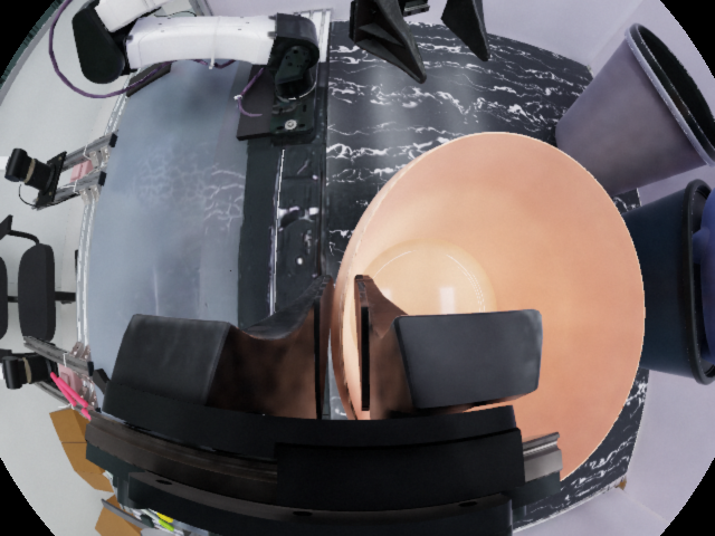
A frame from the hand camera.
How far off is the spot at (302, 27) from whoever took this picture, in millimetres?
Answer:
267 millimetres
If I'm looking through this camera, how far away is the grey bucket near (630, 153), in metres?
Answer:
0.246 metres
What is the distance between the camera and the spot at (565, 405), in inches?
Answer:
6.8 inches
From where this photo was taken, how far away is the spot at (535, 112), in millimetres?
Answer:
415 millimetres
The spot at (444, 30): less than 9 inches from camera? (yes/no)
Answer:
no
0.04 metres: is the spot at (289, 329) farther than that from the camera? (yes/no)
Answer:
yes
